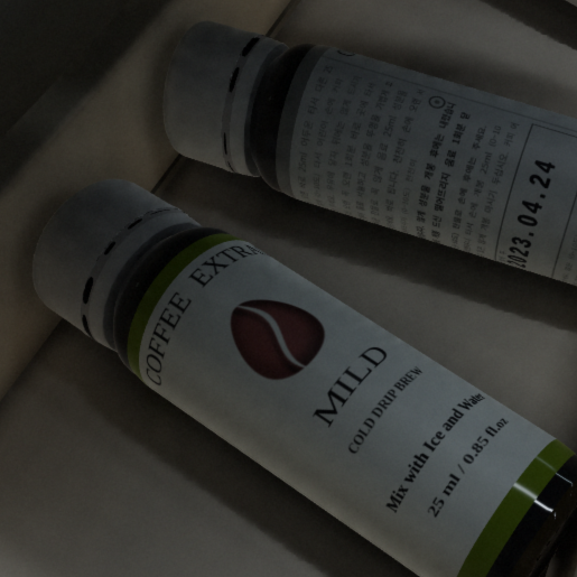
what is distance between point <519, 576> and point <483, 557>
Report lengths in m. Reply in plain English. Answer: The actual distance between point <519, 576> and point <483, 557> is close to 0.005m.
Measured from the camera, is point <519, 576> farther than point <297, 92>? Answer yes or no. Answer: No
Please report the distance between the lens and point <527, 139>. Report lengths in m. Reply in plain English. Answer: From where the picture was taken, point <527, 139> is about 0.135m away.
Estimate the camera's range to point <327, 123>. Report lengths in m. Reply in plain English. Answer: The z-distance from the camera to point <327, 123> is 0.143m.
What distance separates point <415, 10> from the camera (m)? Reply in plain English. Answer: Along the camera's viewing axis, point <415, 10> is 0.191m out.
